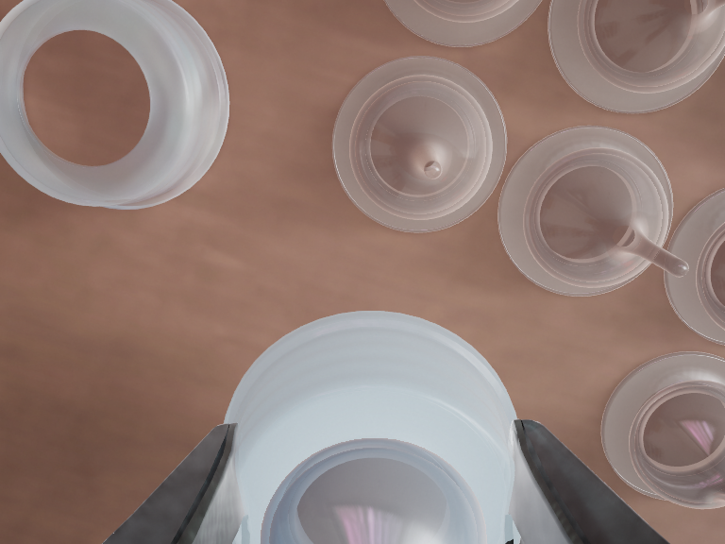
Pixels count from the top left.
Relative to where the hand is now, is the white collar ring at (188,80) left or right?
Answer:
Left.
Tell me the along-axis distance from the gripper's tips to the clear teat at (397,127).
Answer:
5 centimeters.
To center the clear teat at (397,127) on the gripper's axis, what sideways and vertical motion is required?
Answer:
Right: 1 centimeter / up: 3 centimeters.
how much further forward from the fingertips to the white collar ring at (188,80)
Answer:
5 centimeters.
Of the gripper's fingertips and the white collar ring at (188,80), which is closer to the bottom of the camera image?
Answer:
The gripper's fingertips are nearer the bottom of the camera image than the white collar ring at (188,80).
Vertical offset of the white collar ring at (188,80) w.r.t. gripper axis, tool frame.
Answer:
Up: 4 centimeters.
